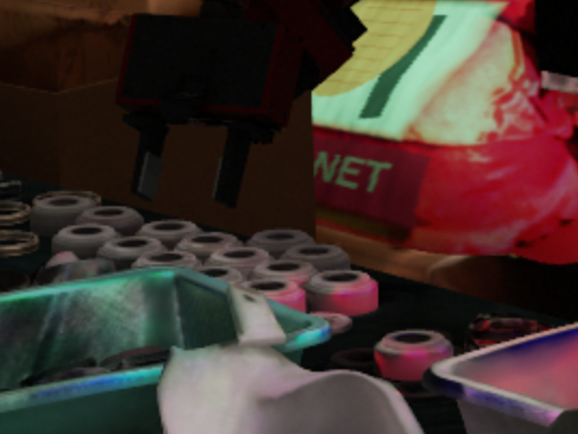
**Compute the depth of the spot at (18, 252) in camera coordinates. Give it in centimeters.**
About 372cm

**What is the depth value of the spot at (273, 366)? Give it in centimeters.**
About 305cm

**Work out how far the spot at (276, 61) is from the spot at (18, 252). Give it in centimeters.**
About 60cm

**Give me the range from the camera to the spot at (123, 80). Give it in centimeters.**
About 326cm

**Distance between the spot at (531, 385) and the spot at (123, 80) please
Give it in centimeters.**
About 51cm

